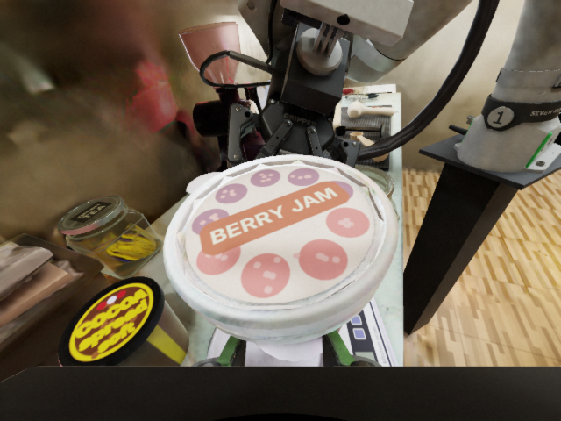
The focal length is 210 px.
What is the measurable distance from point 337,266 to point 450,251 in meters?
0.81

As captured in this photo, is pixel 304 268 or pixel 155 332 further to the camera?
pixel 155 332

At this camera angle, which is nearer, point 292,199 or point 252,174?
point 292,199

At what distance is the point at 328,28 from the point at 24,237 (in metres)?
0.50

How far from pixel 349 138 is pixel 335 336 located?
73.1 centimetres

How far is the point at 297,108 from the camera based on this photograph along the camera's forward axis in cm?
21.6

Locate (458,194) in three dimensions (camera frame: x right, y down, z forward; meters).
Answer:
(0.514, -0.047, 0.606)

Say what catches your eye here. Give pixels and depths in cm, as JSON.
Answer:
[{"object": "glass jar", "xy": [131, 253], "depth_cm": 39.0}, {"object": "cream-white utensil", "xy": [360, 110], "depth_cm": 84.6}]

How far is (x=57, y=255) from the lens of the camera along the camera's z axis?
0.930 ft

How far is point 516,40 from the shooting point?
385 millimetres

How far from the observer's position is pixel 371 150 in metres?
0.31

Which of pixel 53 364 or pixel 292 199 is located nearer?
pixel 292 199

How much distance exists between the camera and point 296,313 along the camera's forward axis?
7.9cm

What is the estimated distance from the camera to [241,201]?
0.14 m

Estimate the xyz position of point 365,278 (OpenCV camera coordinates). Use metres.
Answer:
(0.035, 0.028, 0.086)

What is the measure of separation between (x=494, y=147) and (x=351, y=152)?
48.1 cm

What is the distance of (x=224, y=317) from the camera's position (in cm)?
8.2

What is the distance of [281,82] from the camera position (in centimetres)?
20.1
